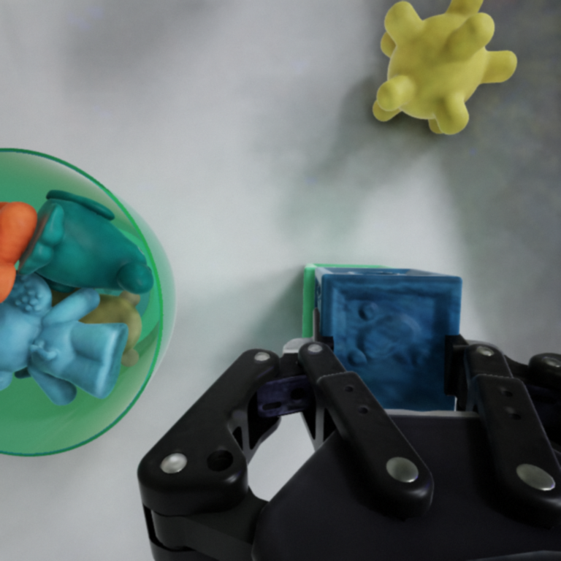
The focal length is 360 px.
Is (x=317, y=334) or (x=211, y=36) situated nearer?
(x=317, y=334)

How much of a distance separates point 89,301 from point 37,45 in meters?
0.187

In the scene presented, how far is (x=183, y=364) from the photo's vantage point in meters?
0.257

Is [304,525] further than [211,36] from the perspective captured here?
No

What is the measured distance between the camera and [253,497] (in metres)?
0.079

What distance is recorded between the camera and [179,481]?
2.92 inches

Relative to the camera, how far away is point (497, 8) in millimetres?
220

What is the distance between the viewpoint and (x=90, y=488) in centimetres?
27.2

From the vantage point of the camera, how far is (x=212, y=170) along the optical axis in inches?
9.56

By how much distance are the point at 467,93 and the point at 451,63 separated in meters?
0.020

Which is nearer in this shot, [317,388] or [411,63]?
[317,388]

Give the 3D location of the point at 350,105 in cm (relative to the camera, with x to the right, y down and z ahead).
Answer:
(4.6, -11.4, 23.2)

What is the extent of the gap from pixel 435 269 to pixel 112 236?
20.2cm

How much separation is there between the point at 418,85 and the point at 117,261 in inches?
7.41

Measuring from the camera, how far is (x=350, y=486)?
7.5 cm

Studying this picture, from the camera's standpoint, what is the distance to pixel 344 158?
9.27 inches

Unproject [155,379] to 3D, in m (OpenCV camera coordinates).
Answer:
(-0.091, 0.072, 0.260)

